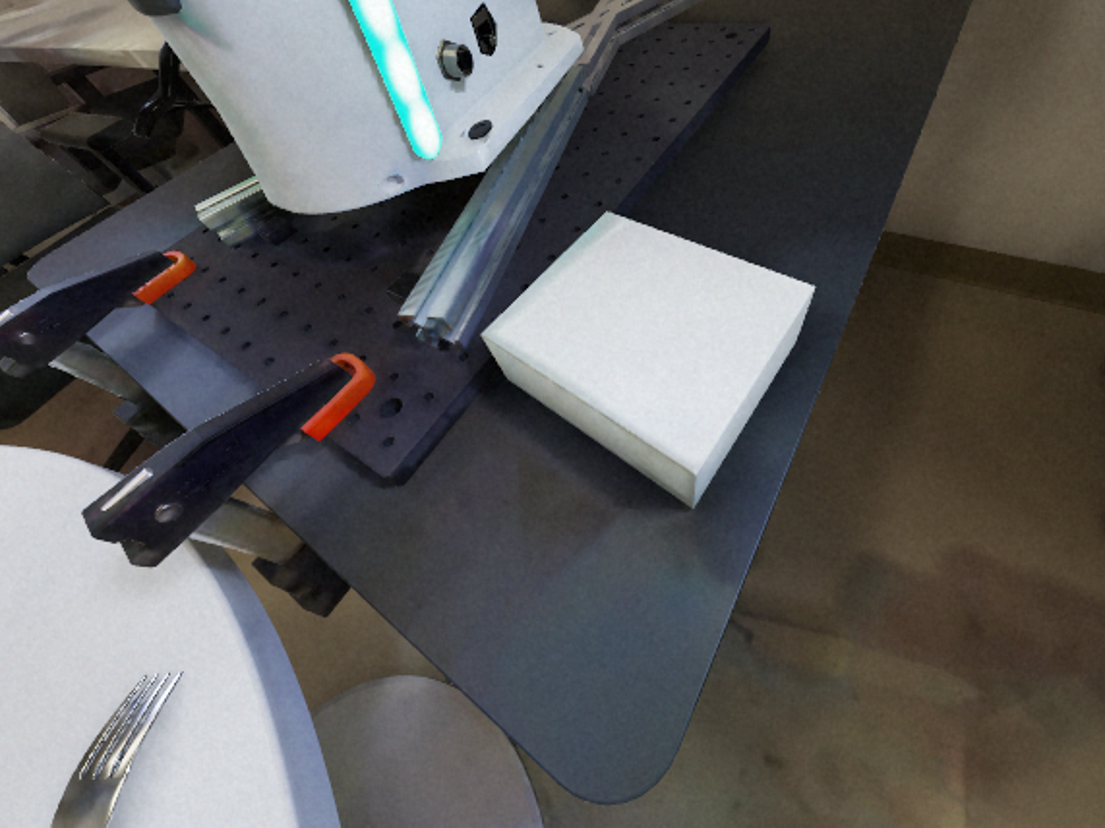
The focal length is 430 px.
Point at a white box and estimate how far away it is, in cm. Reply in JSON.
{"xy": [666, 354], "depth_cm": 15.9}
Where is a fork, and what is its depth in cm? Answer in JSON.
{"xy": [93, 803], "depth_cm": 16.8}
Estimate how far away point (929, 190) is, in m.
1.008
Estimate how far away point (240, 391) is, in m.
0.239
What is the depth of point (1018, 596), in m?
0.742
